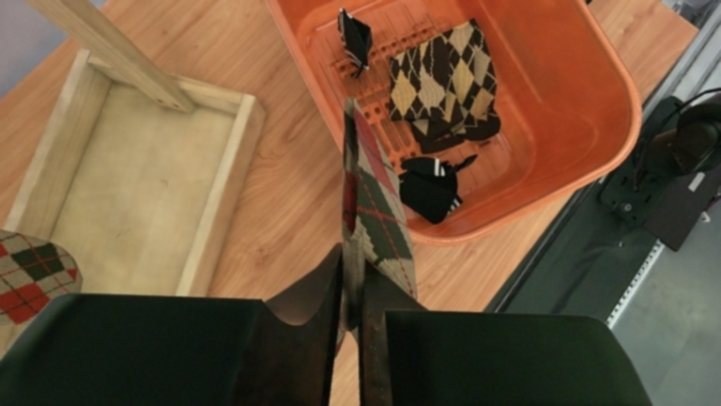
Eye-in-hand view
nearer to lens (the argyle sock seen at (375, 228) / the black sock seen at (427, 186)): The argyle sock.
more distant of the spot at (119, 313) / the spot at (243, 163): The spot at (243, 163).
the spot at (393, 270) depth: 104 millimetres.
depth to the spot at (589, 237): 451 millimetres.
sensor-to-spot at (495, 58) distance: 442 millimetres.
